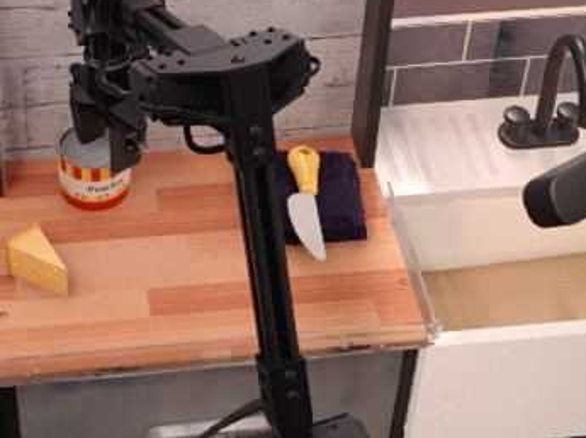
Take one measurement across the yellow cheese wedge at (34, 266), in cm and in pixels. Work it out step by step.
Physical size ≈ 5.7 cm
Opposite edges: (13, 234), (50, 291)
Apparent size = √((50 − 13)² + (291 − 234)²) = 68 px
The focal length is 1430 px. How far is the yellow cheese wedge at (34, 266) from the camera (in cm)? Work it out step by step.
Depth = focal length × physical size ÷ apparent size = 1430 × 5.7 ÷ 68 = 119.9 cm
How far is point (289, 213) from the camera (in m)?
1.219
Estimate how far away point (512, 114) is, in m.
1.301
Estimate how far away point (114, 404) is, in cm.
118.0
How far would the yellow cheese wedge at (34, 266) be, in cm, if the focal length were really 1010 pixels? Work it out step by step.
Depth = focal length × physical size ÷ apparent size = 1010 × 5.7 ÷ 68 = 84.7 cm
